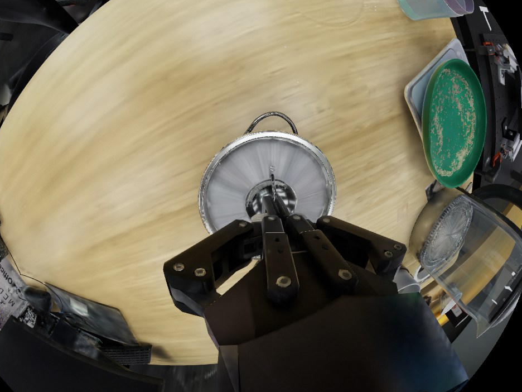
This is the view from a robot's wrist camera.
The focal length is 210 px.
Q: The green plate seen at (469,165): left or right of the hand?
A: right
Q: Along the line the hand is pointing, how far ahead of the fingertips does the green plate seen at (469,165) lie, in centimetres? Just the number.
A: 2.8
